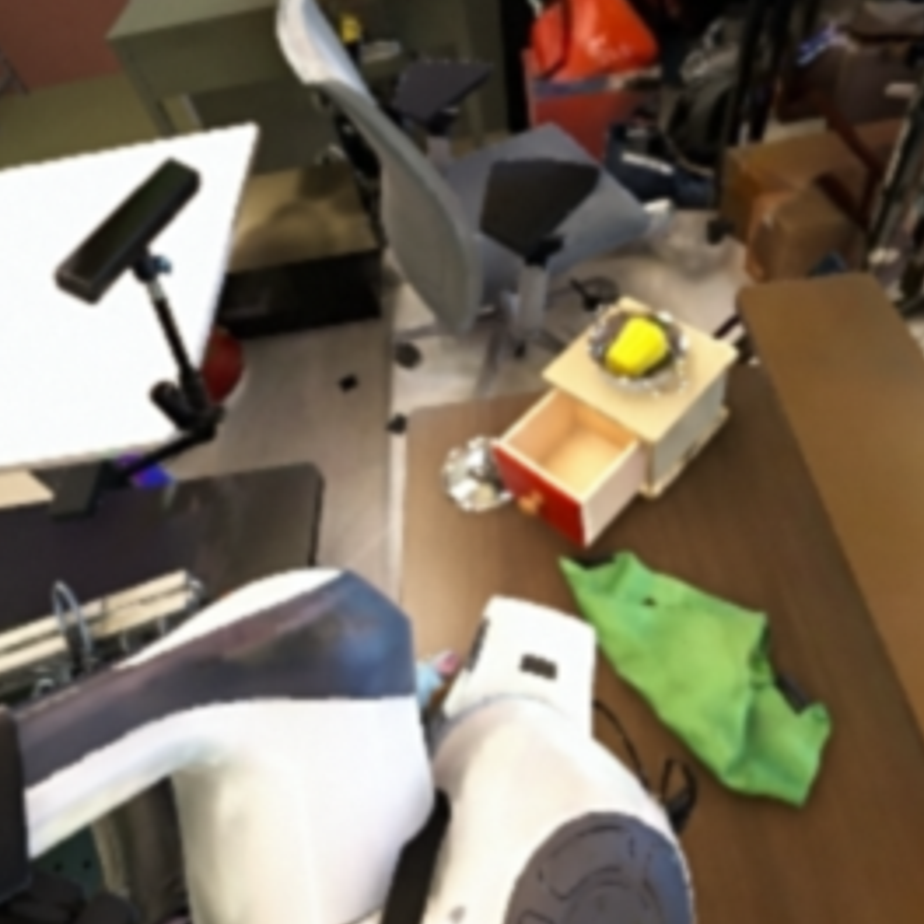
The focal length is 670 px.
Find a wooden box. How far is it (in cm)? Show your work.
Location: (607, 432)
Edge pixels: (553, 362), (677, 472)
Span in the image = √((677 − 553)² + (472 − 362)²) = 166 px
Actual span ≈ 18.3 cm
Distance = focal length × actual span / span in the image = 670 × 18.3 / 166 = 73.9 cm
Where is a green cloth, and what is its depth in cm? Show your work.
Location: (771, 736)
Edge pixels: (654, 707), (753, 612)
Span in the image = √((753 − 654)² + (707 − 612)²) = 137 px
Actual span ≈ 12.4 cm
Distance = focal length × actual span / span in the image = 670 × 12.4 / 137 = 60.6 cm
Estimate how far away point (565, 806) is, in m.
0.222
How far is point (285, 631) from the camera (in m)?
0.239
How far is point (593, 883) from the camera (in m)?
0.210
